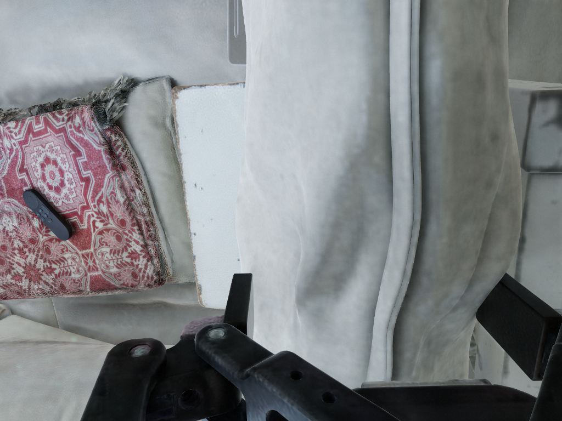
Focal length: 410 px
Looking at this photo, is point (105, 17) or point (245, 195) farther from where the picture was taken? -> point (105, 17)
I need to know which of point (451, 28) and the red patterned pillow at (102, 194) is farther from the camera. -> the red patterned pillow at (102, 194)
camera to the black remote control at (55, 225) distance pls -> about 73 centimetres
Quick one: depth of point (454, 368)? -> about 17 centimetres
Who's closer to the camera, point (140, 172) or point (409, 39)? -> point (409, 39)
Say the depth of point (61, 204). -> about 72 centimetres
